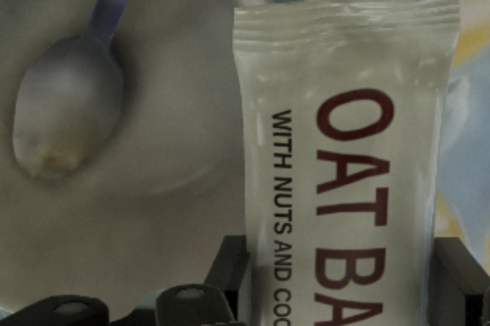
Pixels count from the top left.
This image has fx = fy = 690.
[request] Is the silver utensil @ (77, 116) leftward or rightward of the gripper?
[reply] left
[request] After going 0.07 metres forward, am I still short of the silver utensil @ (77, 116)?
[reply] yep
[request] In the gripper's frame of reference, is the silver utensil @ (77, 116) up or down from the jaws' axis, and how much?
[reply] up: 0.027 metres
